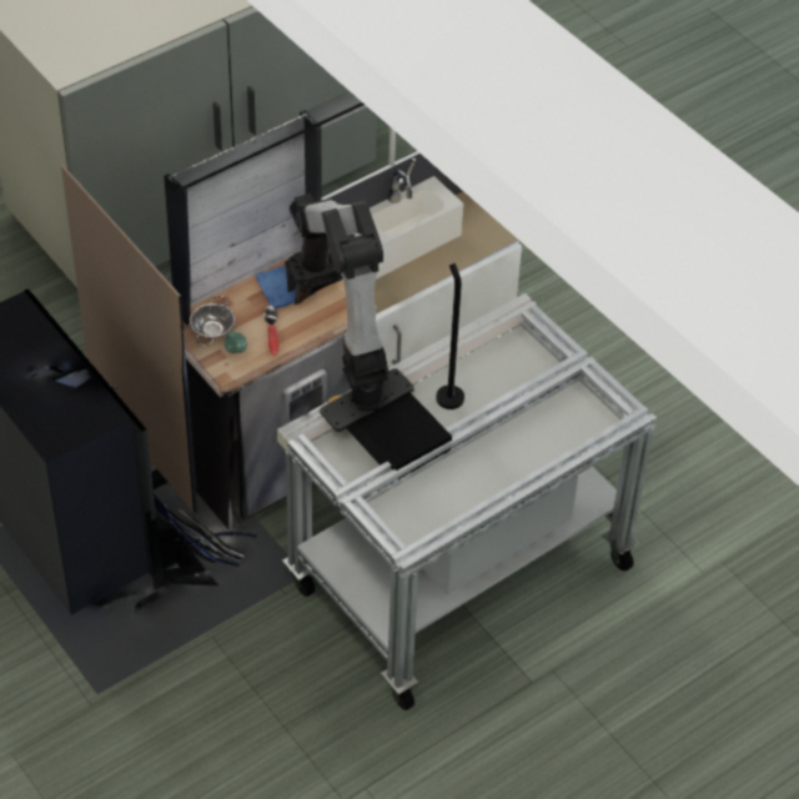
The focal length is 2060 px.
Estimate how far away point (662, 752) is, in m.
4.362
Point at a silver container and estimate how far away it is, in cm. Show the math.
Location: (212, 327)
Edge pixels: (195, 331), (229, 309)
Apparent size = √((229 - 195)² + (331 - 309)²) = 40 px
Actual size ≈ 8.7 cm
Distance from the camera = focal length × actual size / apparent size = 2060 × 8.7 / 40 = 448.1 cm
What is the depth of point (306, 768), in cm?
431.4
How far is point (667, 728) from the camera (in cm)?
440.0
